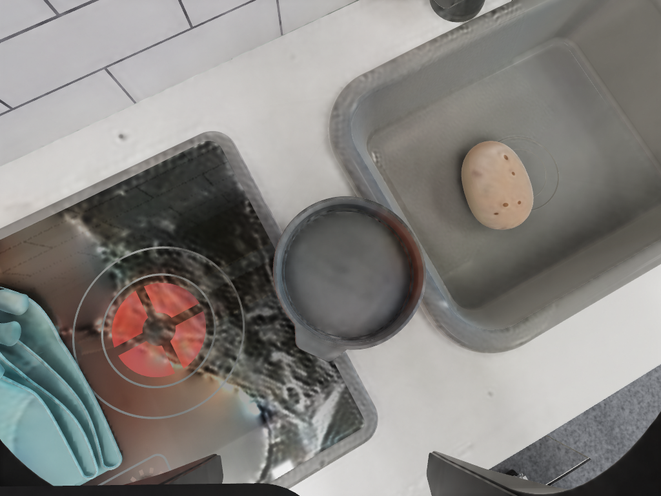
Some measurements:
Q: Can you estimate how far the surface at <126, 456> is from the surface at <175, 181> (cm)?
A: Around 14.8 cm
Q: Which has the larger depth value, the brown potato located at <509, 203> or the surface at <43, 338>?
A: The brown potato located at <509, 203>
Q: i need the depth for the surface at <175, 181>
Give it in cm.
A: Around 23.5 cm
